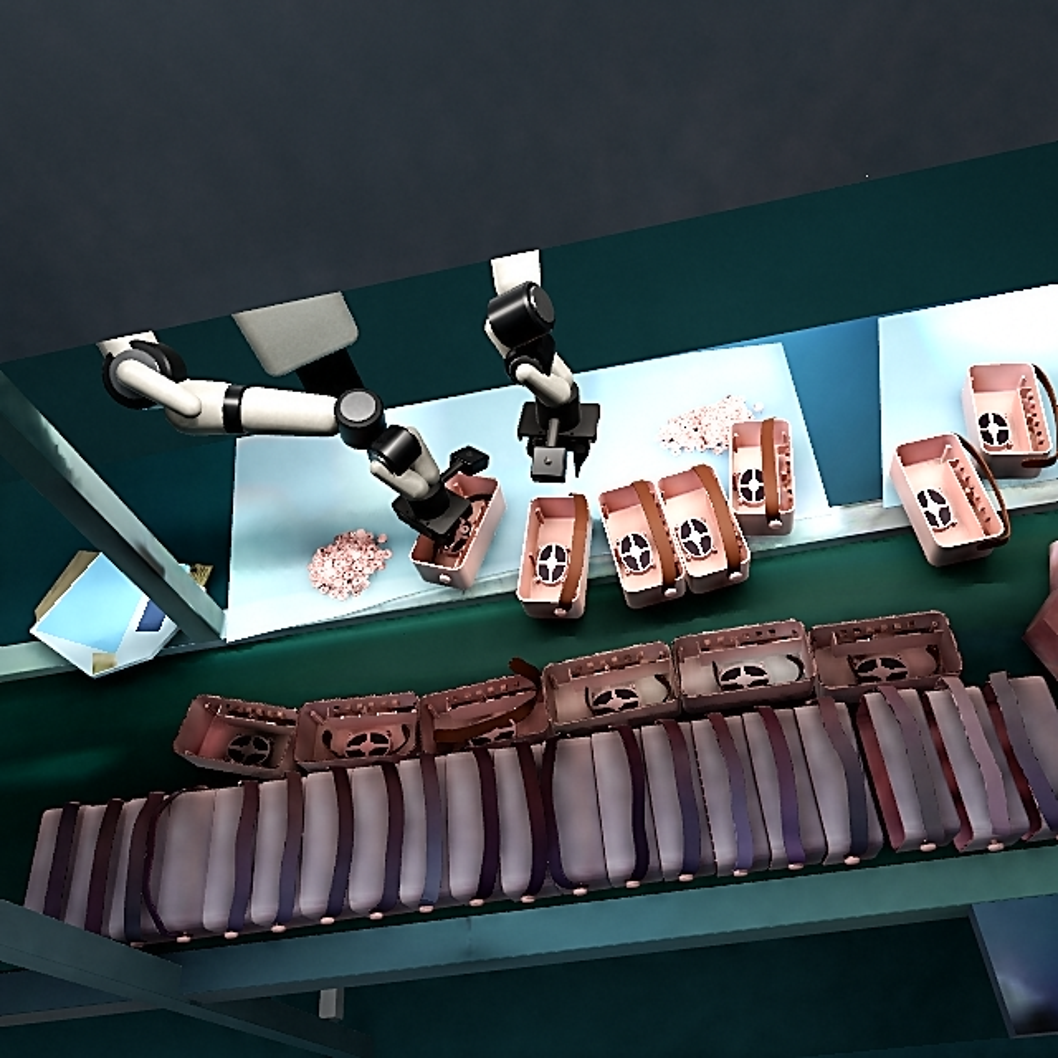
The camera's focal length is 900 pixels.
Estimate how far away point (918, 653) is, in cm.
115.9
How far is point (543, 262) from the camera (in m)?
2.91
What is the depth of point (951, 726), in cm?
102.4
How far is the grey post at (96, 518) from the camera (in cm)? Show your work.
True size ≈ 6.2 cm
Edges: (81, 533), (118, 498)
Size in pixels = √((118 − 81)² + (533 − 498)²) = 51 px
Distance from the camera = focal length × true size / size in pixels = 900 × 6.2 / 51 = 109.4 cm
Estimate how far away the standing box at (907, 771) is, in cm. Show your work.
True size ≈ 18.2 cm
Edges: (883, 686), (930, 851)
Size in pixels = √((930 − 883)² + (851 − 686)²) = 172 px
Distance from the camera = focal length × true size / size in pixels = 900 × 18.2 / 172 = 95.2 cm
